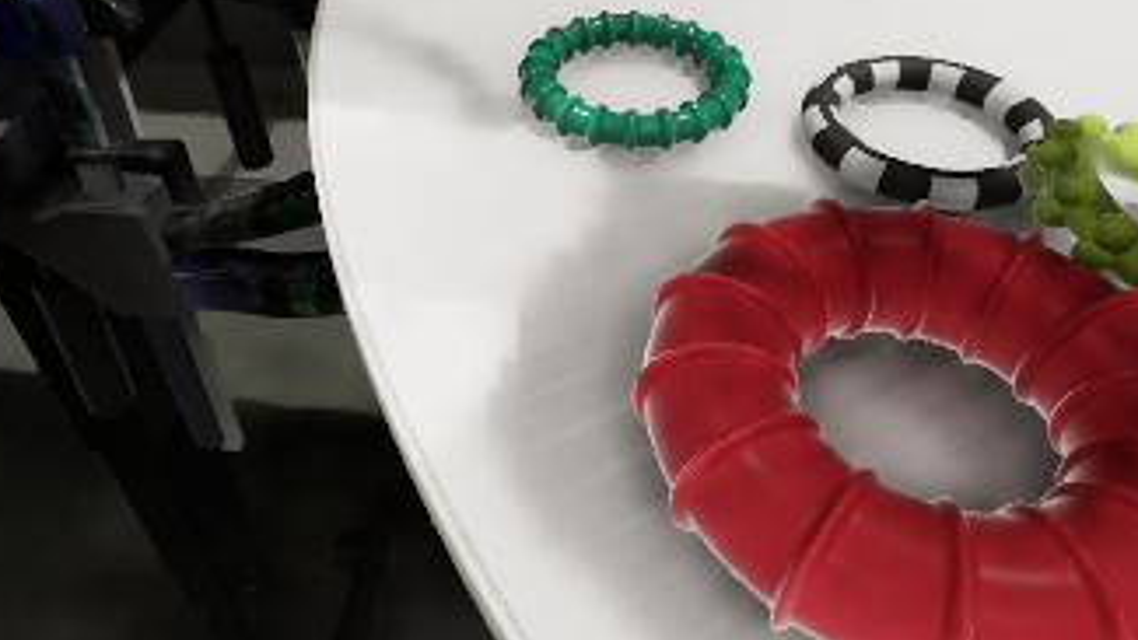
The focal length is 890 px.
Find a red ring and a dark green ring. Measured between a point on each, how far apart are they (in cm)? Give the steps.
Red ring: at (1122, 561), depth ≈ 11.8 cm
Dark green ring: at (572, 117), depth ≈ 23.2 cm
Offset across the image ≈ 9.0 cm
Depth offset = 23.2 − 11.8 = 11.4 cm
Distance = √(offset across the image² + depth offset²) = √(9.0² + 11.4²) = 14.5 cm
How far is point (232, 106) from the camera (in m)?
0.567
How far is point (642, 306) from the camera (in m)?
0.192
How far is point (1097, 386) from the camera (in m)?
0.143
